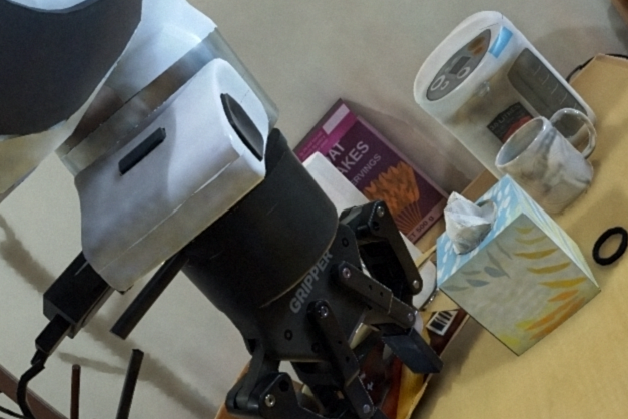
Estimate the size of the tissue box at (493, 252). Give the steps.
Physical size ≈ 17.7 cm
Opposite edges: (447, 205), (563, 322)
Size in pixels = √((563 - 447)² + (322 - 205)²) = 165 px
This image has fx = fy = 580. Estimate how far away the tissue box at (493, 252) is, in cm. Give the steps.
Distance from the camera = focal length · physical size / size in pixels = 580 · 17.7 / 165 = 62.2 cm
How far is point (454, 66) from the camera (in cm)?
79.5
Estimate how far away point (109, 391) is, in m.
1.425
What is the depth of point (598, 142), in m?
0.812
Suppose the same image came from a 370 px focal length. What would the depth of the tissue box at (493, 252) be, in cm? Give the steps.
Distance from the camera = focal length · physical size / size in pixels = 370 · 17.7 / 165 = 39.7 cm
